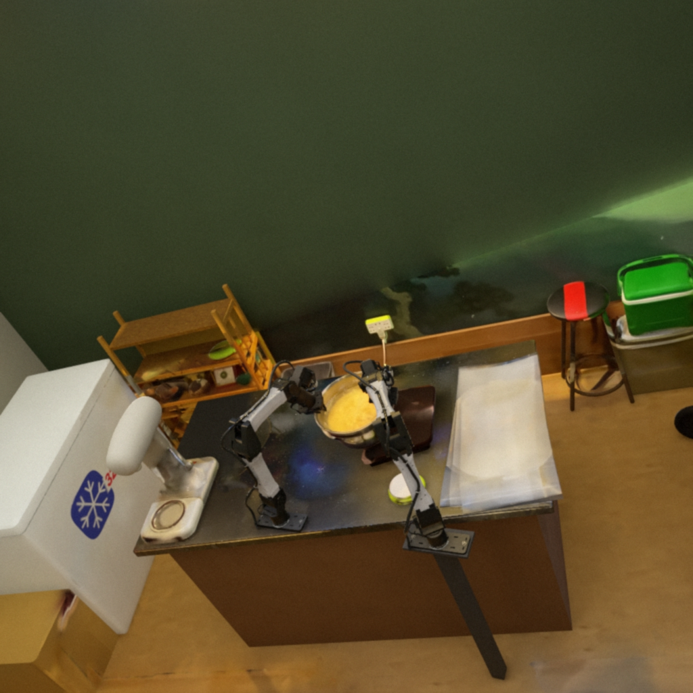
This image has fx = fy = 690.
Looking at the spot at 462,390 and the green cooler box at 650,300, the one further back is the green cooler box at 650,300.
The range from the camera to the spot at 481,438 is 250 centimetres.
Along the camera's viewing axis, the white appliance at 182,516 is 271 centimetres out.
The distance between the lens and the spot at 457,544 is 220 centimetres.
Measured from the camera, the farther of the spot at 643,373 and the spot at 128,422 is the spot at 643,373.
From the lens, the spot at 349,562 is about 270 centimetres away.
